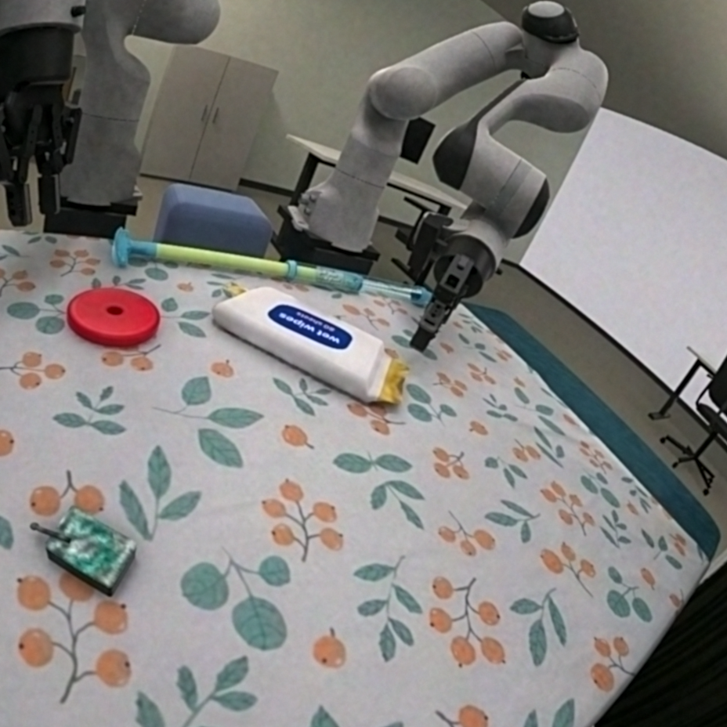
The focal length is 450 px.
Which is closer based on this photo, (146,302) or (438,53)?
(146,302)

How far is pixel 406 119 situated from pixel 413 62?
4.41 inches

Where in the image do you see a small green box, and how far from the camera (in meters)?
[92, 547], 0.201 meters

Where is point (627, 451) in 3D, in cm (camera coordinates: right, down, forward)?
(45.8, 14.8, 67.4)

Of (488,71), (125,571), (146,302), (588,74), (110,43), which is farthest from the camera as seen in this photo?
(488,71)

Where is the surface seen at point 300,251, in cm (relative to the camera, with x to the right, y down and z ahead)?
(-12.8, -23.2, 89.8)

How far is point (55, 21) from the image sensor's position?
0.218 metres

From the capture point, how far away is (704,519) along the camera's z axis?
593 millimetres

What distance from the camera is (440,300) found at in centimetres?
53.4

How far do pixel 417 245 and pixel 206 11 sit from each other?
494mm

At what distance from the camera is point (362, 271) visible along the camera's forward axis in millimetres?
929

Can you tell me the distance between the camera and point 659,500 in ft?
1.889

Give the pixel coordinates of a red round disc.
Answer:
[99, 324]

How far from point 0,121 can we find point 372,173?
67.3 cm

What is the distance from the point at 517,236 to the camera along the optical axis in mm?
639

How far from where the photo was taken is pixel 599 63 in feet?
1.954

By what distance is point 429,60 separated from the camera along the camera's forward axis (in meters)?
0.690

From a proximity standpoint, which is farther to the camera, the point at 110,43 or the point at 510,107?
the point at 510,107
